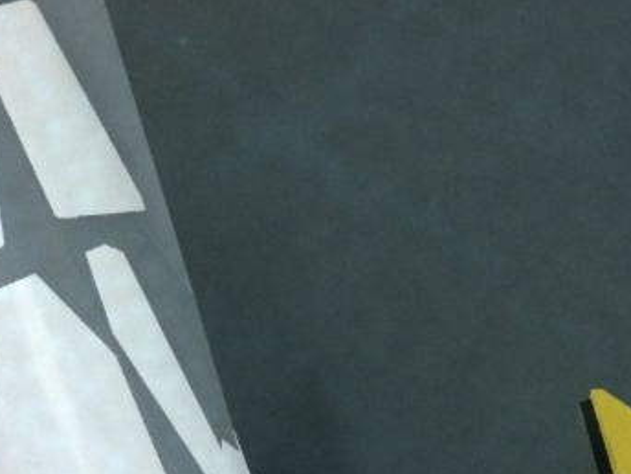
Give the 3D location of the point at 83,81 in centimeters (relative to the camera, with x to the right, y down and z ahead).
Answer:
(-0.7, -0.5, 4.0)

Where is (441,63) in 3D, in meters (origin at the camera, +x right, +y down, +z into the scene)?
(0.026, -0.035, 0.247)

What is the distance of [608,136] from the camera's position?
0.248 metres

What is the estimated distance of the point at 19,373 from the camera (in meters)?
0.036

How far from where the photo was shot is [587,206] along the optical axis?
0.252m

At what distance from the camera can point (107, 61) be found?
0.041 m

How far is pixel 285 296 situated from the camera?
0.261 metres

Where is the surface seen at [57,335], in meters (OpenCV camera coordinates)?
(-0.007, 0.003, 0.036)

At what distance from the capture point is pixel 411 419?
0.869ft

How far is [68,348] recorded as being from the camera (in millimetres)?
36

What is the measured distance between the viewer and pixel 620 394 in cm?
26.0

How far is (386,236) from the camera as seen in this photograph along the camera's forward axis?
25.6 cm
